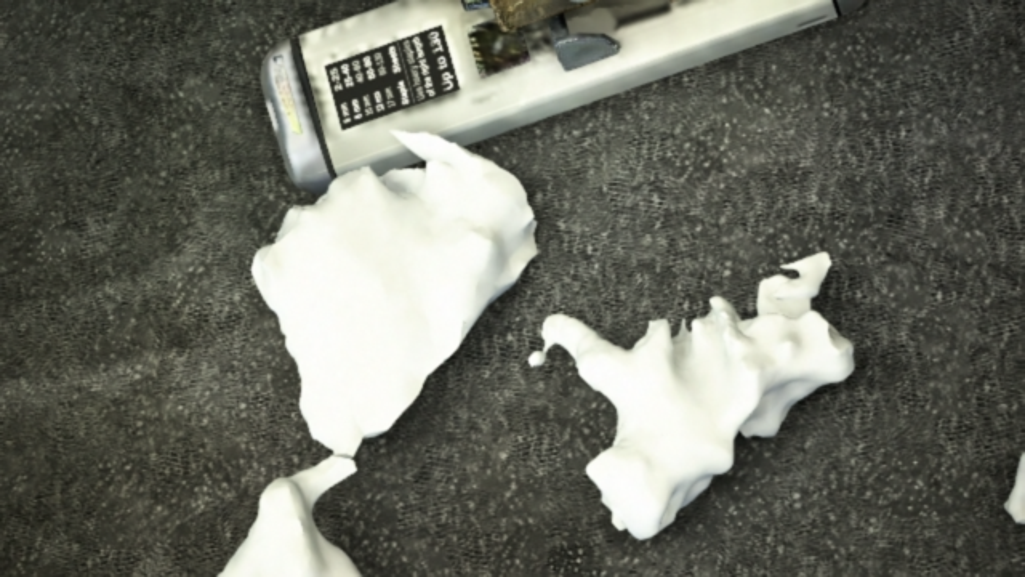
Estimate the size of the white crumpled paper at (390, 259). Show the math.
Actual size ≈ 14.3 cm
Edges: (297, 367), (480, 156)
Size in the image = √((480 - 297)² + (367 - 156)²) = 279 px
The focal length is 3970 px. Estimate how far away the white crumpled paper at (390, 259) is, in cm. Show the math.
Depth = focal length · actual size / size in the image = 3970 · 14.3 / 279 = 203.5 cm
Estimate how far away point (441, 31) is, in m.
2.017
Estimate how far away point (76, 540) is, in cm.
198.6
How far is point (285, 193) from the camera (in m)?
2.032
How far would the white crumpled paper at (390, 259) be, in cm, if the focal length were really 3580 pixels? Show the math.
Depth = focal length · actual size / size in the image = 3580 · 14.3 / 279 = 183.5 cm
